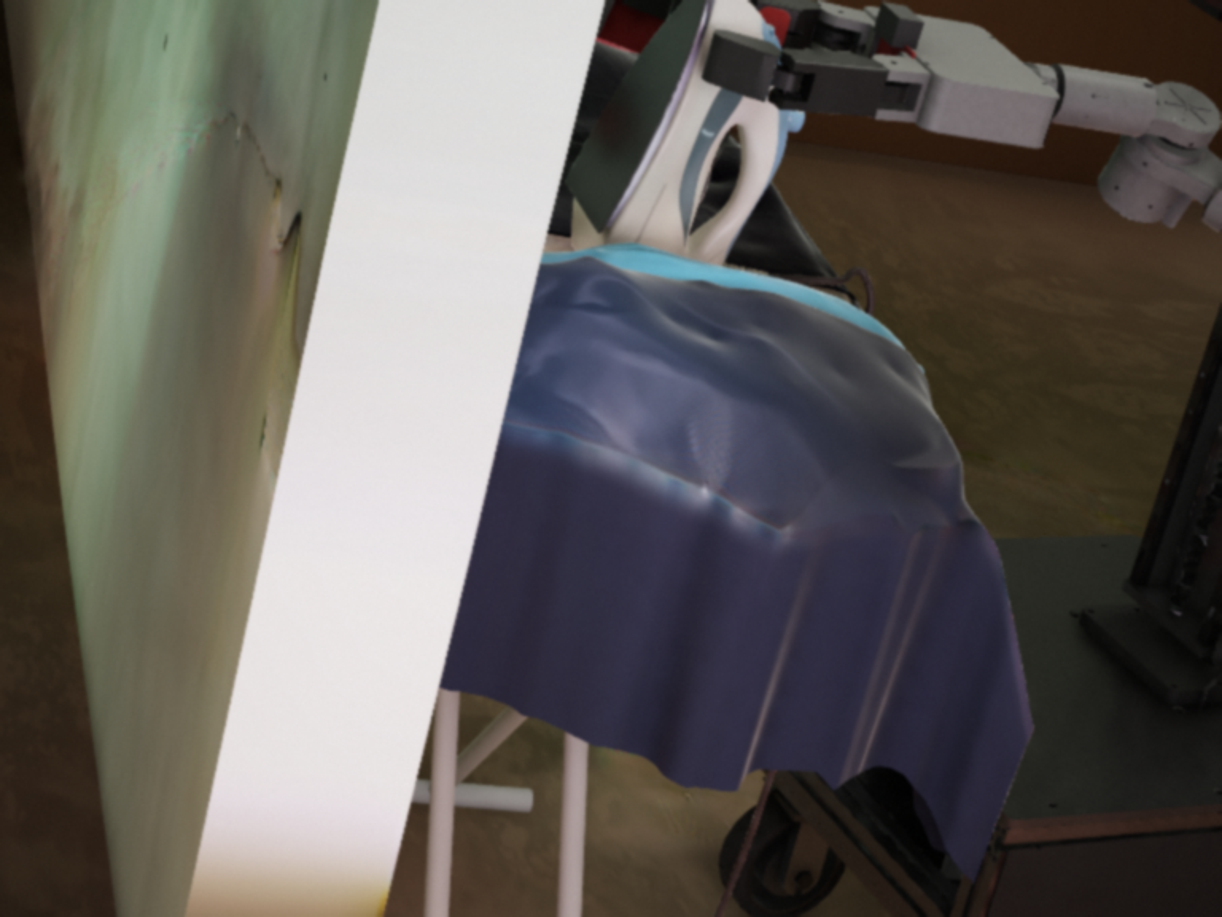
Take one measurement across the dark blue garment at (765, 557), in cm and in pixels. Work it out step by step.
Physical span ≈ 38.0 cm
Edge pixels: (689, 788), (845, 320)
Span in the image = √((845 - 689)² + (788 - 320)²) = 493 px
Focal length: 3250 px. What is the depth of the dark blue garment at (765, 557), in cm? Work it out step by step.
Depth = focal length · physical span / span in the image = 3250 · 38.0 / 493 = 250.5 cm
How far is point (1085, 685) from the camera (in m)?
3.21
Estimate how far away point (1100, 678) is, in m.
3.23
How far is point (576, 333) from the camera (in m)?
2.33
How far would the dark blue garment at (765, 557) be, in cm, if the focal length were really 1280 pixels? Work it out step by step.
Depth = focal length · physical span / span in the image = 1280 · 38.0 / 493 = 98.7 cm
